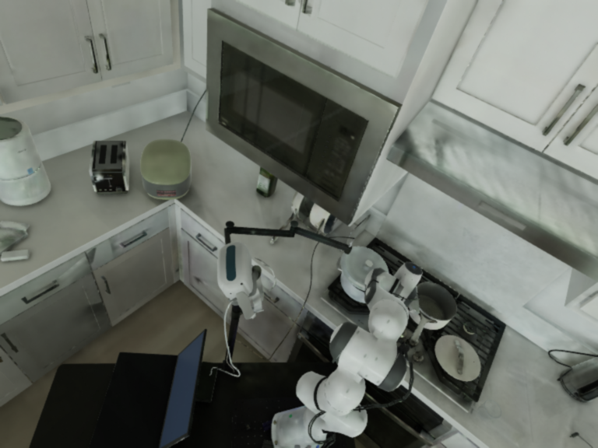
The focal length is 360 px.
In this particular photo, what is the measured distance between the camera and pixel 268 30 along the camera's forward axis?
1153mm

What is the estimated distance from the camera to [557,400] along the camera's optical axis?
1.570 meters

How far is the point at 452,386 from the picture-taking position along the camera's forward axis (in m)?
1.536

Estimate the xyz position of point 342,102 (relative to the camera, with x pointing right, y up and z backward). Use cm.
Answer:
(13.0, 36.5, -108.2)

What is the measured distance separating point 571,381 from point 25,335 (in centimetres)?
250.5

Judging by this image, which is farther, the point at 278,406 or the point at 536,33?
the point at 278,406

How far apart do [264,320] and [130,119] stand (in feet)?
4.841

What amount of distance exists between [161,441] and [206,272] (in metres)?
1.063

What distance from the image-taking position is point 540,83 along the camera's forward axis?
1.009 m

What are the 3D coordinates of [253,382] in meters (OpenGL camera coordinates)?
(-0.197, -0.686, -1.562)

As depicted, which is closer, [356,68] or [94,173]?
[356,68]

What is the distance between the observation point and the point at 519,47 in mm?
998

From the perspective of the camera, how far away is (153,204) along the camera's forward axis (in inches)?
74.51

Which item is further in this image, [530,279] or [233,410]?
[530,279]

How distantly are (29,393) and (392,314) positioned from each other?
2.142 meters

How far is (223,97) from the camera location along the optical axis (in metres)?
1.394

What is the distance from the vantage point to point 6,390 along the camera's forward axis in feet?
5.974
